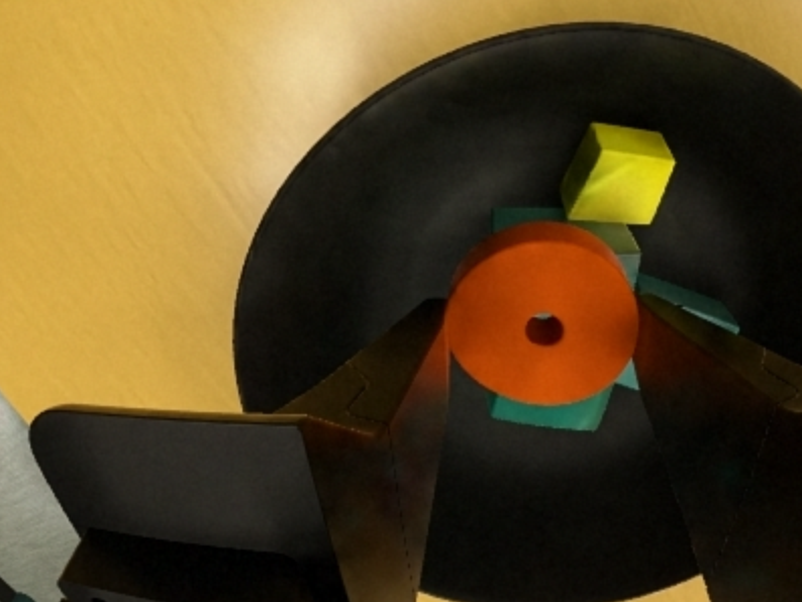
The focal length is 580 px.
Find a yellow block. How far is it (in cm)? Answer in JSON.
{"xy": [625, 174], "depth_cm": 15.0}
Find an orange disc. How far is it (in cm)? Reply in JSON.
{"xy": [572, 269], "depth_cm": 10.2}
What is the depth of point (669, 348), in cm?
9.2
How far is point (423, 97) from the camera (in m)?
0.128
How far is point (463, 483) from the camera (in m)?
0.193
